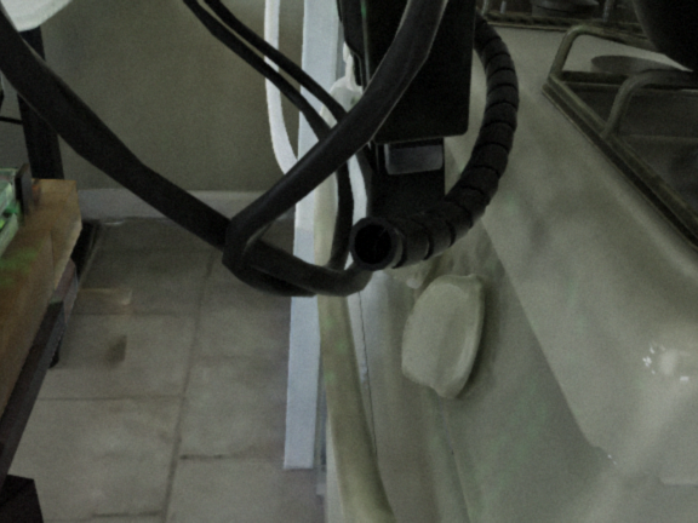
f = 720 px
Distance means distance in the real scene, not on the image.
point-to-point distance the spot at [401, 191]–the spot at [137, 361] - 147.7 centimetres
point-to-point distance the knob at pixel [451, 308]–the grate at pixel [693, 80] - 15.4 centimetres
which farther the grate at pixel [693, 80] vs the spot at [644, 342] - the grate at pixel [693, 80]
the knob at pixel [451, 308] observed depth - 28.6 centimetres
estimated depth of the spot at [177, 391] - 153.2 centimetres
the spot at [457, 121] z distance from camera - 19.7 centimetres
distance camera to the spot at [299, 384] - 119.6 centimetres
